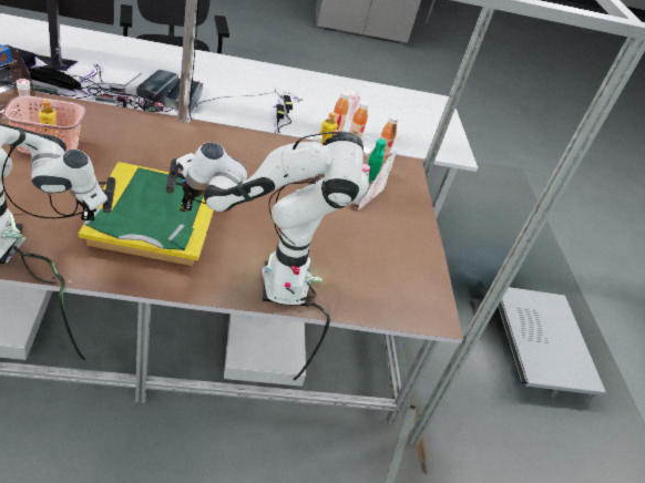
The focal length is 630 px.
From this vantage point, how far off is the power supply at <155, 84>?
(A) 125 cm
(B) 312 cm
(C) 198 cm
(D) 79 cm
B
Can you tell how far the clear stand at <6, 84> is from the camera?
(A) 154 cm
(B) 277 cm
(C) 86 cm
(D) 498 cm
B
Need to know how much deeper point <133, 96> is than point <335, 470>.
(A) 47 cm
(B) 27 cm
A
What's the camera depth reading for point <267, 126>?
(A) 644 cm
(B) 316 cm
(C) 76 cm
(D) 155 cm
B
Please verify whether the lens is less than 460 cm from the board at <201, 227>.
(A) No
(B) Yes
B
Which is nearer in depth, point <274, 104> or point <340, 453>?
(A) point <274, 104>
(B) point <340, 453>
B
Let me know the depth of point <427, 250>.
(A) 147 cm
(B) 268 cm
B
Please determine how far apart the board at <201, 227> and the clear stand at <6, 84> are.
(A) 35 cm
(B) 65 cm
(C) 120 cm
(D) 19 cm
C
